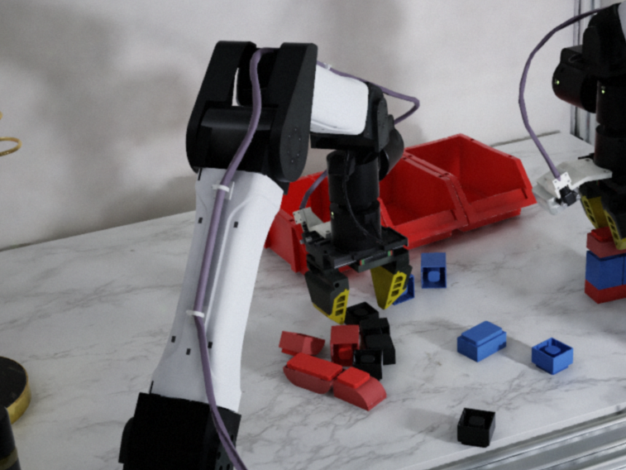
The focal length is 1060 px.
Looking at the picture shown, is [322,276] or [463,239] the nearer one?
[322,276]

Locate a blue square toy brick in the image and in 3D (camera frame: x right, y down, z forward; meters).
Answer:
(556, 357), at (0.260, 0.130, 1.133)

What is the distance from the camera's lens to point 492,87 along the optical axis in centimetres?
175.5

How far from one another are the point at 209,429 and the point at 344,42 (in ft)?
3.026

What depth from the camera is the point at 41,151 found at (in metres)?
1.521

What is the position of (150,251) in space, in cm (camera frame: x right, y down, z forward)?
(-22.9, 2.3, 149.5)

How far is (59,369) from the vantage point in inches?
48.25

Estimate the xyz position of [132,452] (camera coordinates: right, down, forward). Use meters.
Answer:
(-0.143, 0.173, 0.843)

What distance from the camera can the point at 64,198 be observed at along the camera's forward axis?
156.0 cm

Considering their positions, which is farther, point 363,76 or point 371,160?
point 363,76

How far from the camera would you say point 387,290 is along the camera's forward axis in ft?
4.084

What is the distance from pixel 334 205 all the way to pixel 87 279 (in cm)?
41.2

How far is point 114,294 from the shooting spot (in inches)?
54.45

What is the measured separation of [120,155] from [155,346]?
409 millimetres

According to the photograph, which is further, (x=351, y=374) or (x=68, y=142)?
(x=68, y=142)

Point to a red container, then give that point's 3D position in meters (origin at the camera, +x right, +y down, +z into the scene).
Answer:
[493, 177], at (0.264, -0.084, 1.553)

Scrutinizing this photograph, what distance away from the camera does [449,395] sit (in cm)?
112.5

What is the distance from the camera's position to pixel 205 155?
0.896m

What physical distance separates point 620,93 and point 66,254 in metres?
0.790

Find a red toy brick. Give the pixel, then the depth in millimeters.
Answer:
(370, 387), 1118 millimeters
